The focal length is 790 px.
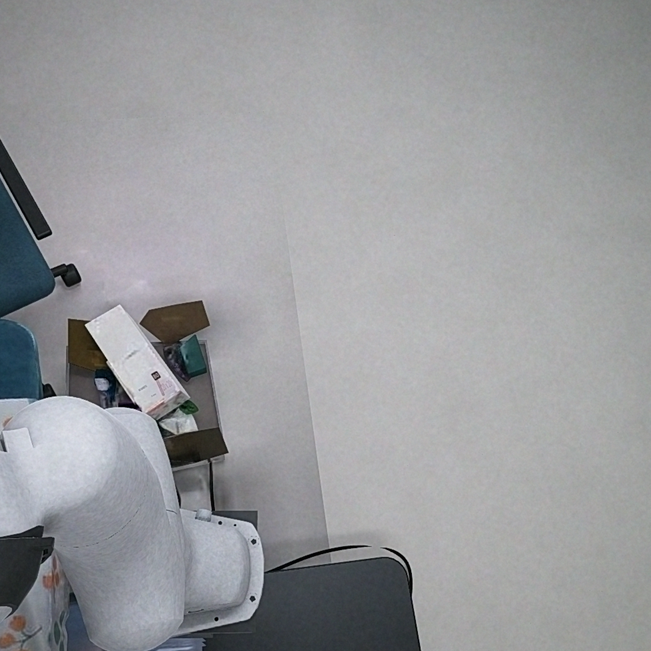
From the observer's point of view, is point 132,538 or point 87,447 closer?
point 87,447

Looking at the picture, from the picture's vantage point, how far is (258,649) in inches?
64.31

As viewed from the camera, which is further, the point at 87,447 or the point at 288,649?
the point at 288,649

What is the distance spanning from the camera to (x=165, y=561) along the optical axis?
0.765 metres

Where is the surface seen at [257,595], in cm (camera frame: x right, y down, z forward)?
(-9.8, 38.6, 113.3)

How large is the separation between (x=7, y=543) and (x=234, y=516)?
0.694 metres

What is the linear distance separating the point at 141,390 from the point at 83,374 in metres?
0.210

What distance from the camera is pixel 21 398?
1245 mm

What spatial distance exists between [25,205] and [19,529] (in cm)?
109.7

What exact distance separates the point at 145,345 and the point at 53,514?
1175mm

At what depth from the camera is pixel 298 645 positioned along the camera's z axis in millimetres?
1644

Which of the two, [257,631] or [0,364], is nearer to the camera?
[0,364]

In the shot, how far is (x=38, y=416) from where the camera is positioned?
1.906 ft

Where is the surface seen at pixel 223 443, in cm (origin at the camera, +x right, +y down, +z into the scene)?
(-22.5, 26.0, 174.0)

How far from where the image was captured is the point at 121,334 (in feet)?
5.661

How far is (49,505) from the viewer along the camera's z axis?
56.0cm

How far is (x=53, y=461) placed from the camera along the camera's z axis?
56.4cm
